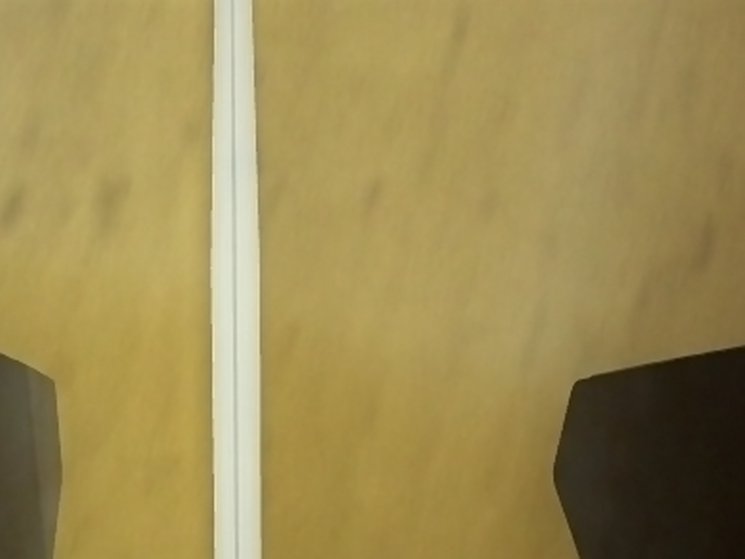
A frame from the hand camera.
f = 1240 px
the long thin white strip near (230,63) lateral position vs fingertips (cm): left by 0.6
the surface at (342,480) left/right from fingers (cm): right by 0.9
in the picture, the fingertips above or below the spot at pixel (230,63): below
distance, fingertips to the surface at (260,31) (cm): 7.6
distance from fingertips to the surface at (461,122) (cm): 7.3
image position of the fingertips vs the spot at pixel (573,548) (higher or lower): higher
